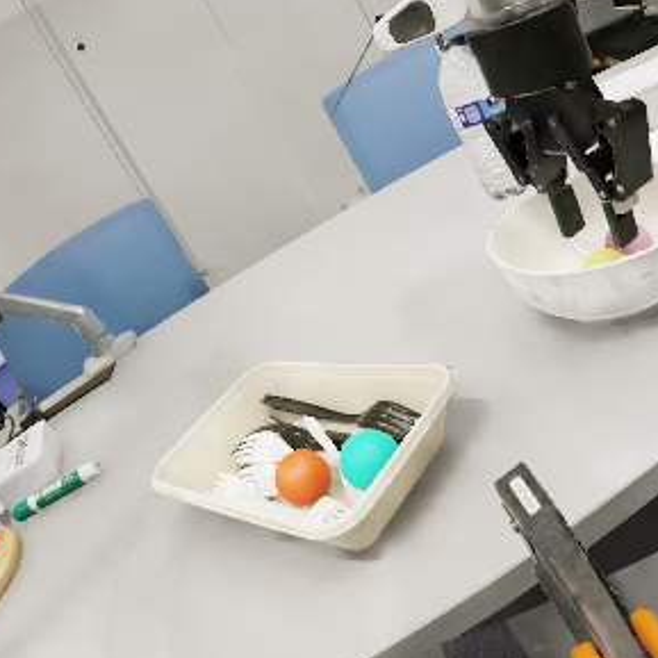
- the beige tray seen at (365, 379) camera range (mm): 484
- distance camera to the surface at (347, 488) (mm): 436
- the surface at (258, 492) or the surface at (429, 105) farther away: surface at (429, 105)
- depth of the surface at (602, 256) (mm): 453
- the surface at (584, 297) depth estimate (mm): 414
